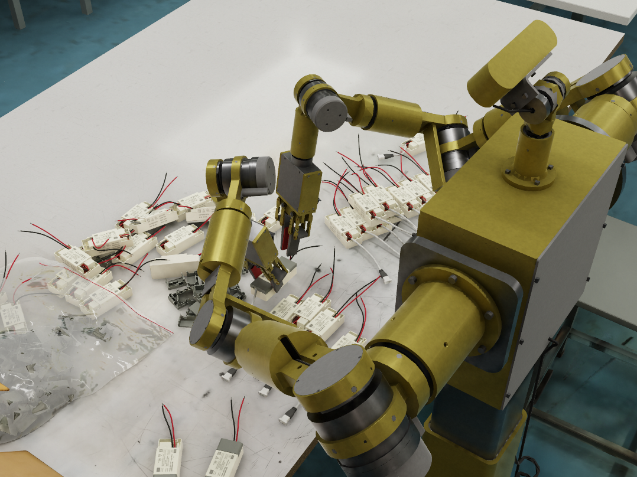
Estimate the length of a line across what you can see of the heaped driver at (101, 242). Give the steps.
Actual span: about 10.8 cm
Edges: (81, 243), (132, 241)
Span in pixels = sqrt((132 - 81)^2 + (243 - 241)^2) = 51 px
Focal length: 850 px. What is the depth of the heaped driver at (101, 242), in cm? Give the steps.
Distance = focal length * actual span / span in pixels = 850 * 10.8 / 51 = 180.0 cm
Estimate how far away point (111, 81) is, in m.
2.38
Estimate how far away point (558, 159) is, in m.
1.16
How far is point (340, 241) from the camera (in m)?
1.89
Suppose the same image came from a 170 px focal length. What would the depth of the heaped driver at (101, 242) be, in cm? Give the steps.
Distance = focal length * actual span / span in pixels = 170 * 10.8 / 51 = 36.0 cm
